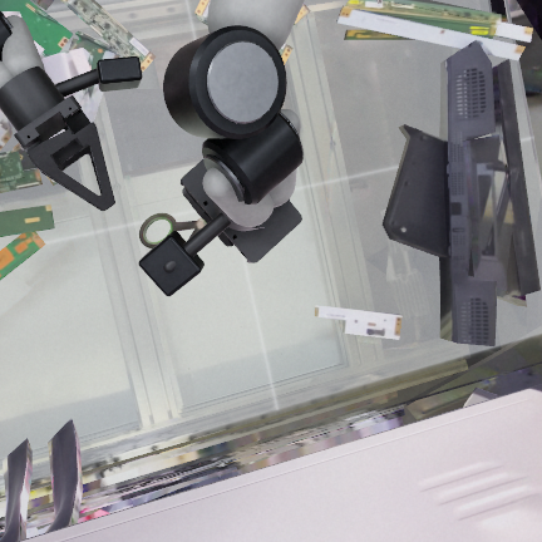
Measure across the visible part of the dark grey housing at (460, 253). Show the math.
True span ≈ 40.3 cm
Edges: (440, 97), (473, 344)
Span in the image = √((473 - 440)² + (344 - 97)²) = 249 px
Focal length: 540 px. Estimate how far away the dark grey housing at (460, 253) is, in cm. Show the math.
Distance from the camera = focal length · true span / span in the image = 540 · 40.3 / 249 = 87.4 cm
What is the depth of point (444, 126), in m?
0.884
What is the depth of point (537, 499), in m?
0.416
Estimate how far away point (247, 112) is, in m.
0.321
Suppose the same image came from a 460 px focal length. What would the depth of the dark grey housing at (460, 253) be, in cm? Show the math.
Distance from the camera = focal length · true span / span in the image = 460 · 40.3 / 249 = 74.4 cm
